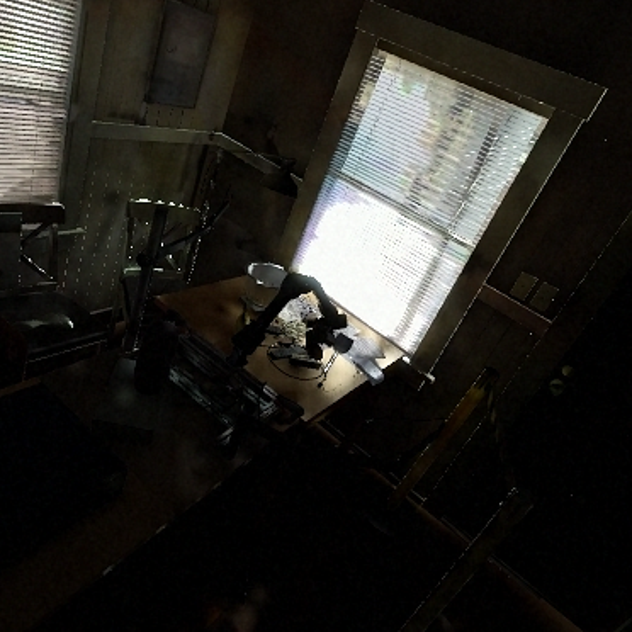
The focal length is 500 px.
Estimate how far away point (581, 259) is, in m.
2.065
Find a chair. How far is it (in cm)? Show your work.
Pixel: (12, 308)
Edges: (2, 203), (62, 361)
Apparent size = √((62 - 2)² + (361 - 203)²) = 169 px
True size ≈ 71.1 cm
Distance from the camera = focal length × true size / apparent size = 500 × 71.1 / 169 = 210.4 cm
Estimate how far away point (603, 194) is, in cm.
197.1
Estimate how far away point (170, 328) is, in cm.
153.3
